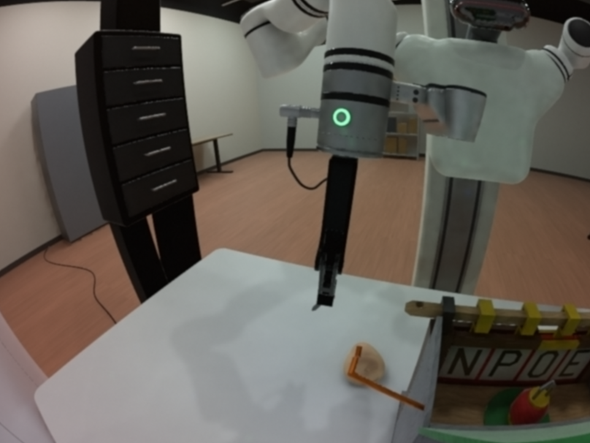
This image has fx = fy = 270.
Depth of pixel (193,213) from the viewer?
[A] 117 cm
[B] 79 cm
[A]
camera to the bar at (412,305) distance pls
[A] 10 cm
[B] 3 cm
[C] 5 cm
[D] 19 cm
[D]
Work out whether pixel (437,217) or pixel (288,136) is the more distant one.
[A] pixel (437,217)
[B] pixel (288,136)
[A]
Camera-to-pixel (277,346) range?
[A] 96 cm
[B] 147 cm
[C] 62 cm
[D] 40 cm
[D]
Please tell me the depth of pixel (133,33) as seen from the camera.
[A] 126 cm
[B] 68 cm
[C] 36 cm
[B]
